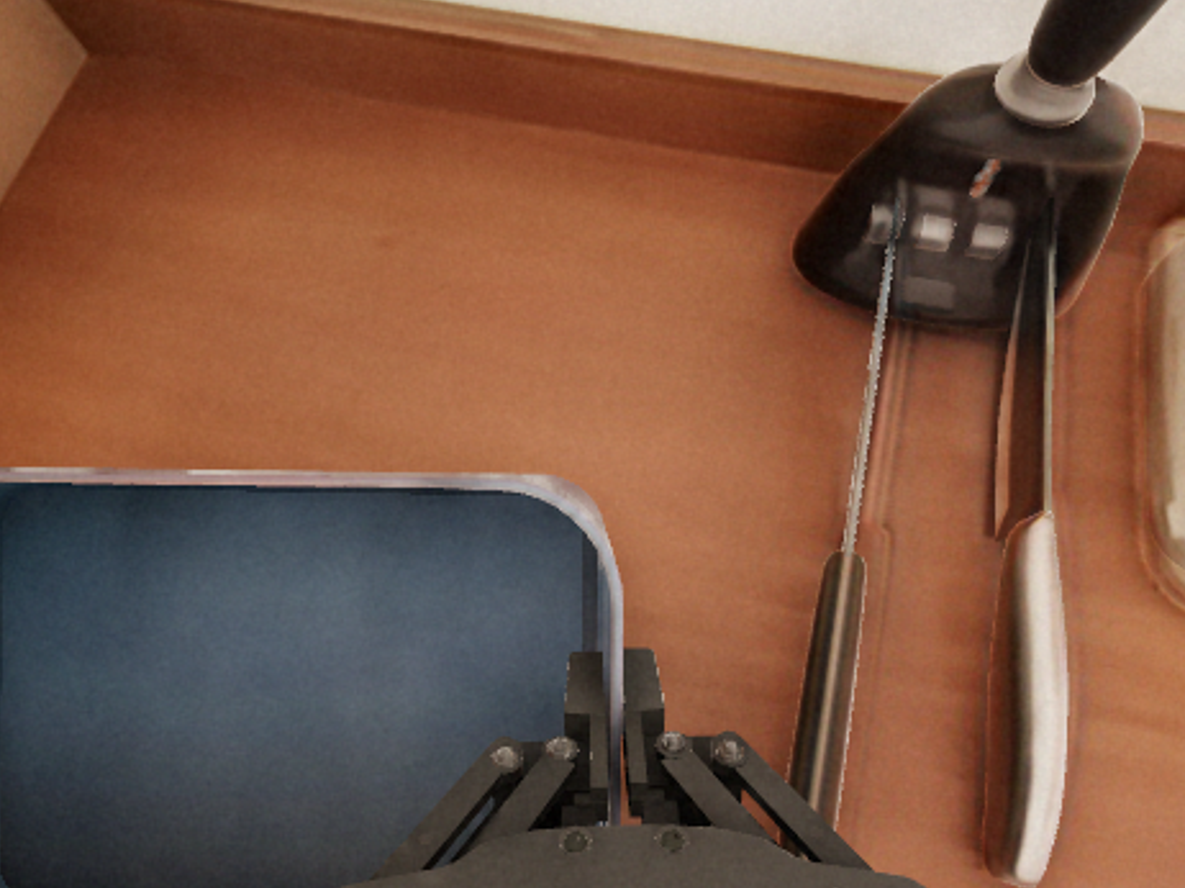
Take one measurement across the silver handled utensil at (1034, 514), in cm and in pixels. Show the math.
Actual size ≈ 23.5 cm
Edge pixels: (1021, 887), (1045, 205)
Apparent size = √((1045 - 1021)² + (887 - 205)²) = 682 px
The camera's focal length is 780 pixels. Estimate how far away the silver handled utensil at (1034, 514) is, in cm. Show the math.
Distance = focal length × actual size / apparent size = 780 × 23.5 / 682 = 26.9 cm
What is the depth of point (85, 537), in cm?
27.1
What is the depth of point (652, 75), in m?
0.35
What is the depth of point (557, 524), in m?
0.26
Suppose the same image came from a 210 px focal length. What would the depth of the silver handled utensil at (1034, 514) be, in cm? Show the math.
Distance = focal length × actual size / apparent size = 210 × 23.5 / 682 = 7.2 cm
